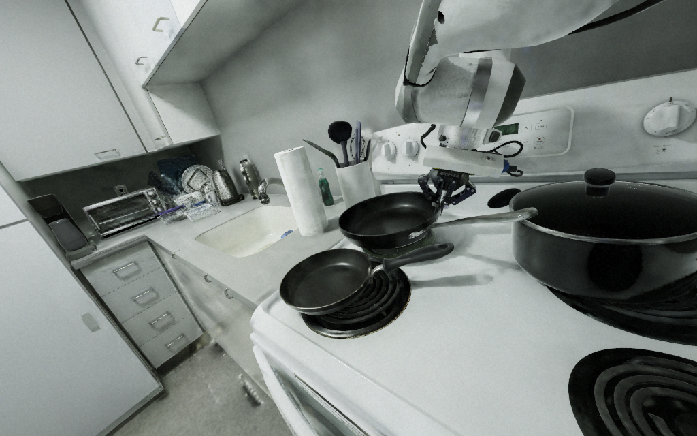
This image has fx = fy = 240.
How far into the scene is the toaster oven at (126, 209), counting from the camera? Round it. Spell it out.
One hundred fifty-six centimetres.
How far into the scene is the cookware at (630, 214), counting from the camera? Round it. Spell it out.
Thirty-two centimetres.
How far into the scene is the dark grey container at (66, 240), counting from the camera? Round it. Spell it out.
One hundred twenty-four centimetres.
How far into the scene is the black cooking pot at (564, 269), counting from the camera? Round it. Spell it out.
Thirty-six centimetres.
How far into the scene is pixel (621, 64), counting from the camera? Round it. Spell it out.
Forty-eight centimetres.
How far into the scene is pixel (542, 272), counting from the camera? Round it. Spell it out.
Thirty-nine centimetres.
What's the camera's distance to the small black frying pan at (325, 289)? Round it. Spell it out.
Fifty-three centimetres.
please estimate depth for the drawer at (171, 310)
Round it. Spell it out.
One hundred fifty-five centimetres.
